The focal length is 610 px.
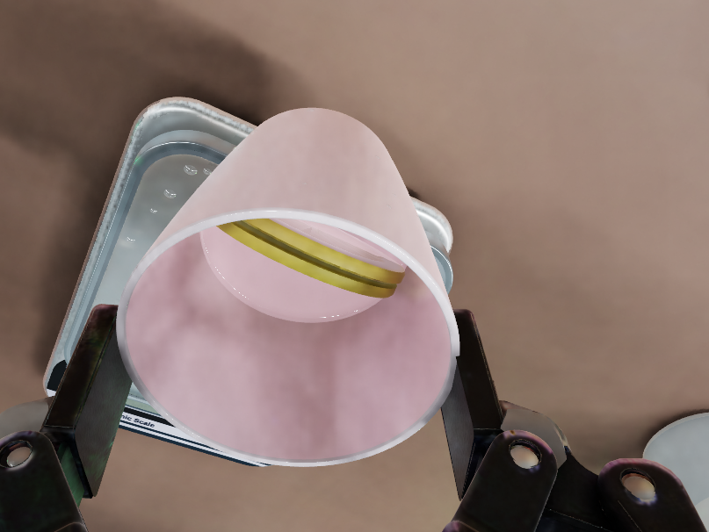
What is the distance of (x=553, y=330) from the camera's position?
1.093ft

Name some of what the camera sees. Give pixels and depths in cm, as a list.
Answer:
- pink cup [323,369]: 17.7 cm

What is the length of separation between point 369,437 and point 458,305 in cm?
17.3

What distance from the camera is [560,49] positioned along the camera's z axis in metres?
0.239

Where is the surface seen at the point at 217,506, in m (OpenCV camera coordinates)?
(-0.096, 0.168, 0.426)

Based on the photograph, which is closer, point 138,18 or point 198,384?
point 198,384

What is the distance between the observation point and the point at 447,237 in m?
0.267

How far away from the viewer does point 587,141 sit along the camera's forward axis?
26.4cm

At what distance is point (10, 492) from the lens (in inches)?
3.89

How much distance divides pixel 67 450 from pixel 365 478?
322 millimetres

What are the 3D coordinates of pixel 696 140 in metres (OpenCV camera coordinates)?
(0.145, -0.054, 0.267)

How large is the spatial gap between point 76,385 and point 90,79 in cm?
16.0

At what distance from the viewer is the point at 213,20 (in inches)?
8.84

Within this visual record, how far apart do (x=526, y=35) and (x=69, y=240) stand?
22.1 cm

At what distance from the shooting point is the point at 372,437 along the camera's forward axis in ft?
0.506

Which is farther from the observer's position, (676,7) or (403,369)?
(676,7)

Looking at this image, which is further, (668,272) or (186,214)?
(668,272)

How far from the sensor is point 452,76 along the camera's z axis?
243mm
